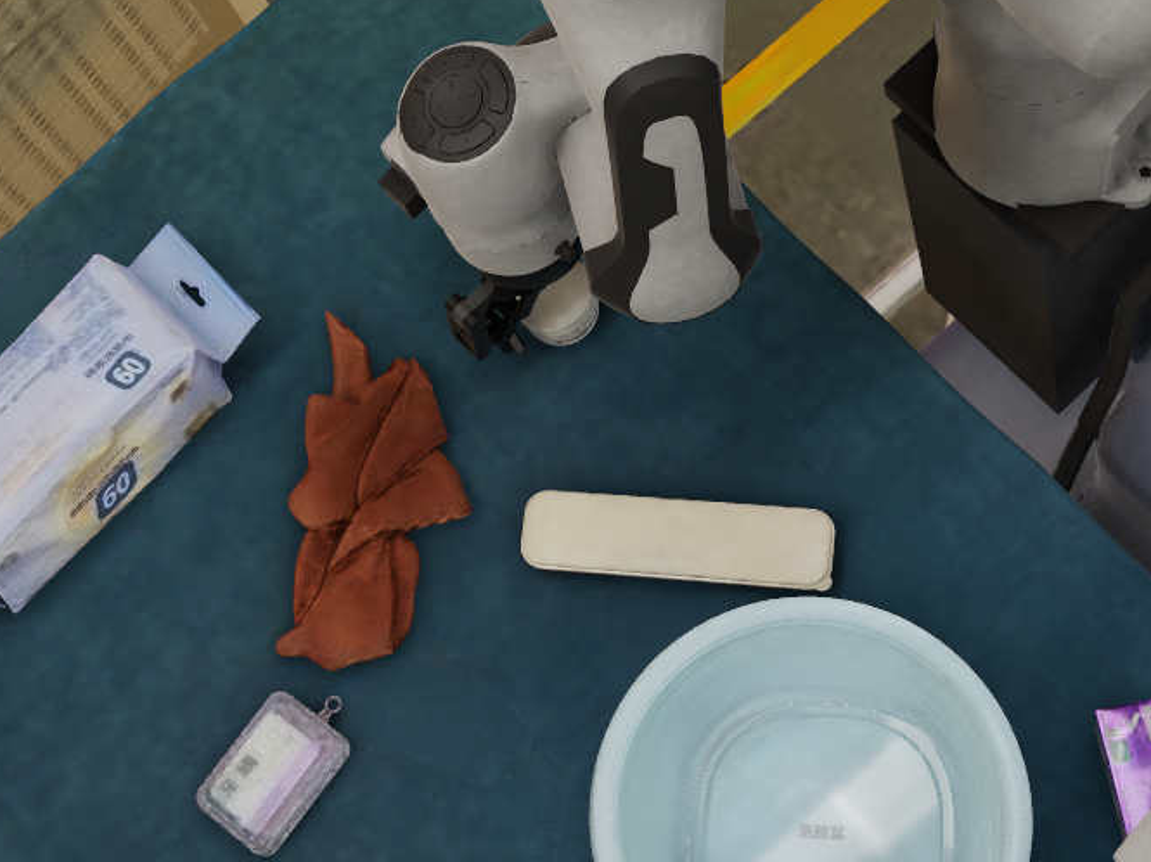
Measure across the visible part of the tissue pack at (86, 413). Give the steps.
Real size ~ 13.3 cm
Edges: (14, 341), (152, 479)
Size in the image = sqrt((152 - 14)**2 + (479 - 341)**2) = 195 px
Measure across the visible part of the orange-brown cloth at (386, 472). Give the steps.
Real size ~ 20.5 cm
Edges: (348, 664), (408, 362)
Size in the image = sqrt((408 - 348)**2 + (664 - 362)**2) = 308 px
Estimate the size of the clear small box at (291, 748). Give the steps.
Real size ~ 10.8 cm
Edges: (228, 831), (333, 695)
Size in the image = sqrt((333 - 228)**2 + (831 - 695)**2) = 172 px
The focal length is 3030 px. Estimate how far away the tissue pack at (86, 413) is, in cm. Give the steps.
Distance from the camera = focal length * real size / size in the image = 3030 * 13.3 / 195 = 206.7 cm
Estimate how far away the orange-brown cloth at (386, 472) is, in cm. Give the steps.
Distance from the camera = focal length * real size / size in the image = 3030 * 20.5 / 308 = 201.7 cm
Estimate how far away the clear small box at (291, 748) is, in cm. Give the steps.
Distance from the camera = focal length * real size / size in the image = 3030 * 10.8 / 172 = 190.3 cm
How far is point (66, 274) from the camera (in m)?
2.107
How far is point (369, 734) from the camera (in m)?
1.944
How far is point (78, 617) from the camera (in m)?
2.017
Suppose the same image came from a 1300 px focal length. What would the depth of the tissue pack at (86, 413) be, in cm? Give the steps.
Distance from the camera = focal length * real size / size in the image = 1300 * 13.3 / 195 = 88.7 cm
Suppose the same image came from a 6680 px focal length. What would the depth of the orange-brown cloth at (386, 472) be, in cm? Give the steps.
Distance from the camera = focal length * real size / size in the image = 6680 * 20.5 / 308 = 444.6 cm
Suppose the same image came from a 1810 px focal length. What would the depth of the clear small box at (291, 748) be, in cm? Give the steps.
Distance from the camera = focal length * real size / size in the image = 1810 * 10.8 / 172 = 113.7 cm
